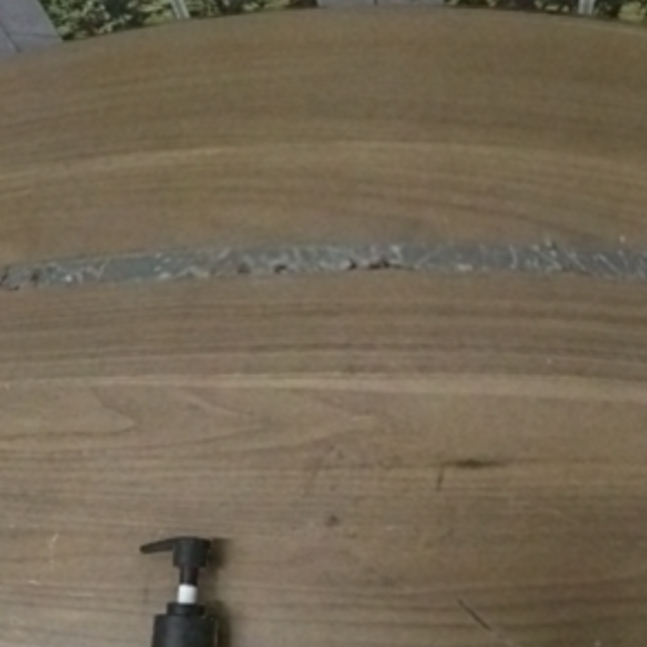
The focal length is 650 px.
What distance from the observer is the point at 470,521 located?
0.29m

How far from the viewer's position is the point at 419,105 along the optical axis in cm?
43.1

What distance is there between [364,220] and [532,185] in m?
0.11

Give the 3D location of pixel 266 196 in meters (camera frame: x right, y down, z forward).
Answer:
(-0.035, -0.080, 0.401)

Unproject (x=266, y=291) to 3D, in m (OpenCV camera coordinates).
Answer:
(-0.031, -0.018, 0.365)

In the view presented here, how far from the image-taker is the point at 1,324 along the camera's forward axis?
14.95 inches

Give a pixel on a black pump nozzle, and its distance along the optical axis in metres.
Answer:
(189, 637), 0.248 metres

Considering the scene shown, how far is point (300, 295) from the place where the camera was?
1.185 feet

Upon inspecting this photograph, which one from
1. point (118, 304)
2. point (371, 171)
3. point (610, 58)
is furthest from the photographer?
point (610, 58)

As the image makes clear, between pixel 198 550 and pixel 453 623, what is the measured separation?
121 mm

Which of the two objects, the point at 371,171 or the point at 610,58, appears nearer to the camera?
the point at 371,171

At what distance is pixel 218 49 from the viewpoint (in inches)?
19.27

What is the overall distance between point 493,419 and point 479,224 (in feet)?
0.40

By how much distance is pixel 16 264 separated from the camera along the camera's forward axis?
0.40 metres

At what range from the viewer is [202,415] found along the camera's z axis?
1.087 feet

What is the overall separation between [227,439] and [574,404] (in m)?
0.18

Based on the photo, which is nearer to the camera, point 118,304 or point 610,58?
point 118,304

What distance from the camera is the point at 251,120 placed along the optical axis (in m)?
0.44
